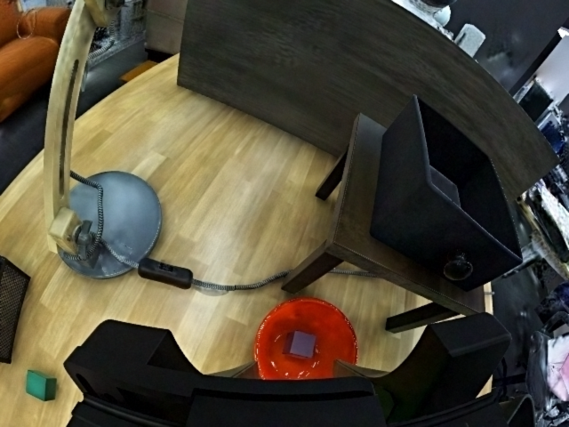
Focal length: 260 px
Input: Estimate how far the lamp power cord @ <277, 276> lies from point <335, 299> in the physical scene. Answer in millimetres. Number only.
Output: 84
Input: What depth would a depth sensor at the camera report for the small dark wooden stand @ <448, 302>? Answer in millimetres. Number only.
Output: 191
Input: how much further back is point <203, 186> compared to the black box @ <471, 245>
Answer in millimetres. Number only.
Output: 188
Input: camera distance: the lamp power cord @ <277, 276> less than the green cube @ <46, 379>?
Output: no
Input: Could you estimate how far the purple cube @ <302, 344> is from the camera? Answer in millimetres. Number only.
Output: 243
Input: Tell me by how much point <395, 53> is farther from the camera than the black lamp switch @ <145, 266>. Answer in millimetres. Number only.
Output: 54
